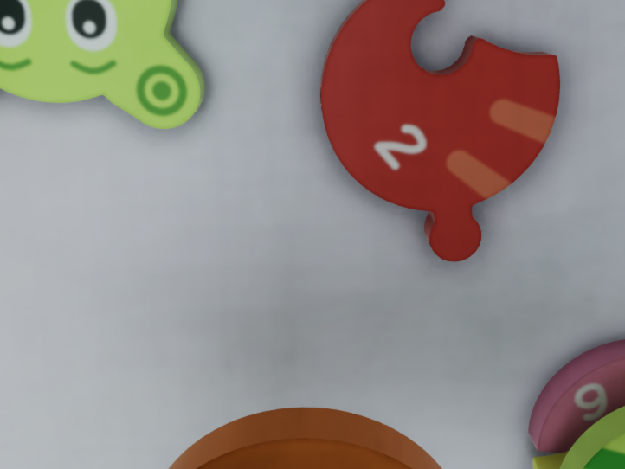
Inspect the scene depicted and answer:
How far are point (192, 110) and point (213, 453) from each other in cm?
7.9

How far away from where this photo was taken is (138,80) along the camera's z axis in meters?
0.16

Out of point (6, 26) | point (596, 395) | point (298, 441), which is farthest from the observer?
point (596, 395)

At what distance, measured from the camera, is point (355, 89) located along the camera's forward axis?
157 millimetres

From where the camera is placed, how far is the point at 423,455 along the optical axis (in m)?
0.11

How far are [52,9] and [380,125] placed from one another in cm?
6.9

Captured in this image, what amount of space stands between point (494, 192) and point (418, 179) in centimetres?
1.7

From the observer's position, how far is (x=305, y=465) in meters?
0.10

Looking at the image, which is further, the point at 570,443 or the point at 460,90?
the point at 570,443

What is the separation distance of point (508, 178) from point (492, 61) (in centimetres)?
2.5

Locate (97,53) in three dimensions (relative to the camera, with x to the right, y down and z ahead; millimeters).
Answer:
(-43, -36, 154)

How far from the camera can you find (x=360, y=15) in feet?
0.50

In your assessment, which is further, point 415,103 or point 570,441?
point 570,441

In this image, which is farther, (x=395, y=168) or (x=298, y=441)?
(x=395, y=168)

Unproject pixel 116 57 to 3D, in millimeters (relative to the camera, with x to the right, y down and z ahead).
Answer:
(-39, -36, 154)

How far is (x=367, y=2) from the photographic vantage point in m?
0.15

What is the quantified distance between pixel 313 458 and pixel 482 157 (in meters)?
0.08

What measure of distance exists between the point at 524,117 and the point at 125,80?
3.23 inches

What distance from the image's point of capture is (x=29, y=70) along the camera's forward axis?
15.5 centimetres

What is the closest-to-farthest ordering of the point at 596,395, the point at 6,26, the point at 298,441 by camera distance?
the point at 298,441 < the point at 6,26 < the point at 596,395

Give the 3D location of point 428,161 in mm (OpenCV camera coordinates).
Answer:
(25, -15, 162)

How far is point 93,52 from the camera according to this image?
15.4 centimetres

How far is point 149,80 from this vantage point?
0.16 meters
